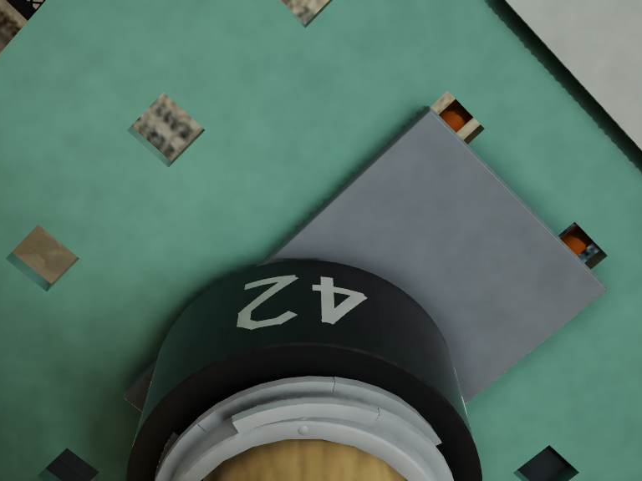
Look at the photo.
is the point at column 120, row 232 behind the extension tube at pixel column 305, row 385 depth-wise
(A) No (B) Yes
Answer: B
is the point at column 69, row 169 behind the point at column 439, row 454 depth-wise
(A) Yes (B) No
Answer: A
is the point at column 584, row 141 behind the point at column 336, row 356 depth-wise
(A) Yes (B) No
Answer: A
